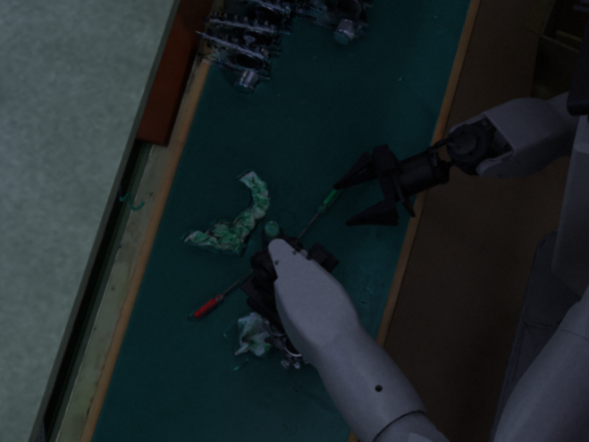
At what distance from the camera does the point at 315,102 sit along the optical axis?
463.9cm

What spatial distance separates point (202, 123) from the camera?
15.168ft

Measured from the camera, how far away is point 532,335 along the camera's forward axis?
5006 millimetres

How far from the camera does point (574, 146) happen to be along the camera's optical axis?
409.5cm

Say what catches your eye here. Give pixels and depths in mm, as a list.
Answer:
- metal mechanism [318,2]: 4672 mm
- green patterned cloth [253,216]: 4538 mm

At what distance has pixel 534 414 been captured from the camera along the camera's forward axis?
3.992m

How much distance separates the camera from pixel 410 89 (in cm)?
464.8

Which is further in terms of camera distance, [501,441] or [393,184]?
[393,184]

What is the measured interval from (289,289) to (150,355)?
41.0cm

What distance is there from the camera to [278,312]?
164.90 inches

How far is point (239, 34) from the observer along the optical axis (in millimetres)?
4638

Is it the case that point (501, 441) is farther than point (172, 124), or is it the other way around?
point (172, 124)

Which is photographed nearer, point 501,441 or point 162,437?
point 501,441

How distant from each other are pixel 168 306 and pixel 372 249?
0.330 meters

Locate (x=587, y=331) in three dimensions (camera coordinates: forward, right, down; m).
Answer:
(4.039, 0.406, 0.153)

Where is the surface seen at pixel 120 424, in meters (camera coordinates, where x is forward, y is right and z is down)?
(4.400, -0.264, 0.308)

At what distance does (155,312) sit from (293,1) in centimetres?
56.9

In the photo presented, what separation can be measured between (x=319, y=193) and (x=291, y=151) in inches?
3.39
